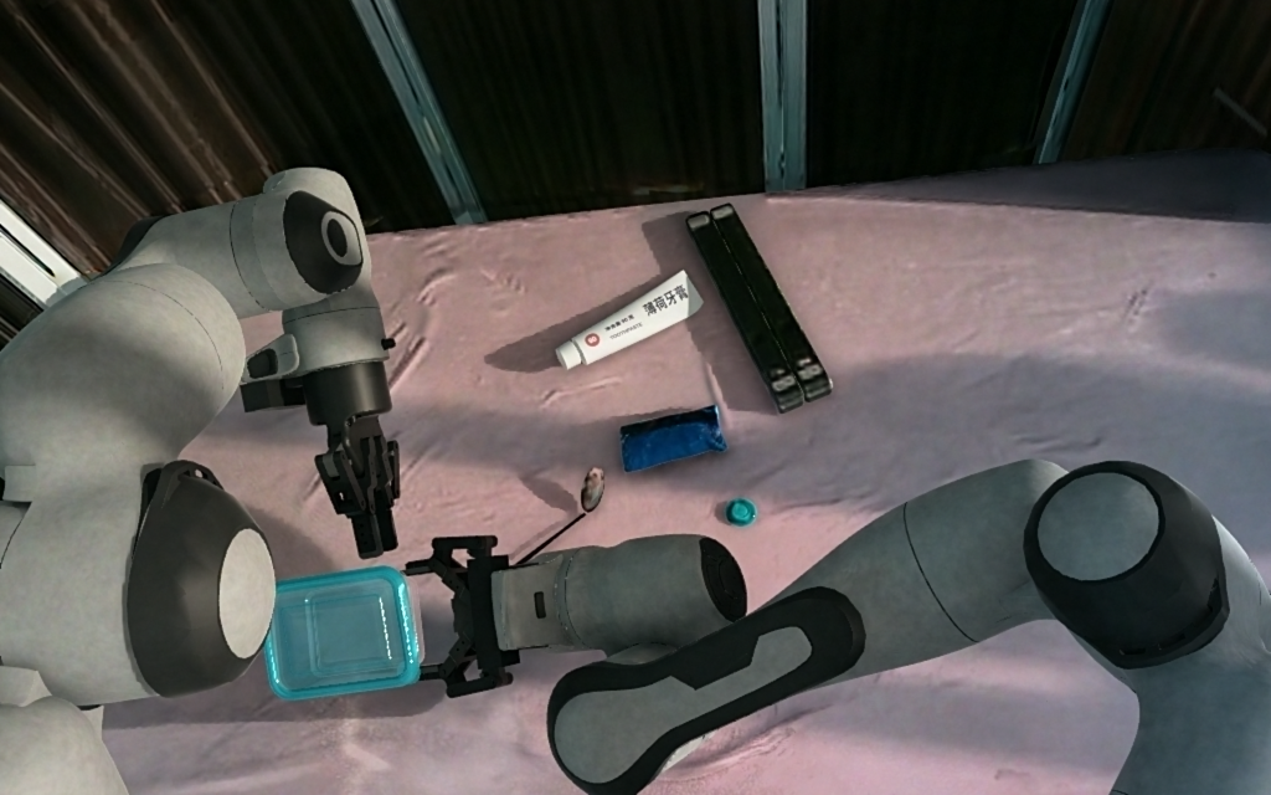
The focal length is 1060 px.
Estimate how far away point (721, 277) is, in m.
1.20
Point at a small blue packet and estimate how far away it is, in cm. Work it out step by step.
Location: (639, 436)
Opposite edges: (620, 450), (719, 427)
Span in the image = √((719 - 620)² + (450 - 427)²) = 102 px
True span ≈ 10.7 cm
Depth = focal length × true span / span in the image = 1060 × 10.7 / 102 = 111.2 cm
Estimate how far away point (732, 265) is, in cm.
120.0
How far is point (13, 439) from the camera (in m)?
0.54
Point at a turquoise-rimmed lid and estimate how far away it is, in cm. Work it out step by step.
Location: (308, 625)
Opposite edges: (330, 573), (347, 692)
Span in the image = √((347 - 330)² + (692 - 573)²) = 120 px
True span ≈ 10.8 cm
Depth = focal length × true span / span in the image = 1060 × 10.8 / 120 = 95.4 cm
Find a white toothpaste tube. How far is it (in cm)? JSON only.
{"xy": [632, 318], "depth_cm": 118.6}
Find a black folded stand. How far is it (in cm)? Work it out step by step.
Location: (721, 258)
Opposite edges: (731, 319), (782, 293)
Span in the image = √((782 - 731)² + (319 - 293)²) = 57 px
True span ≈ 6.3 cm
Depth = focal length × true span / span in the image = 1060 × 6.3 / 57 = 117.2 cm
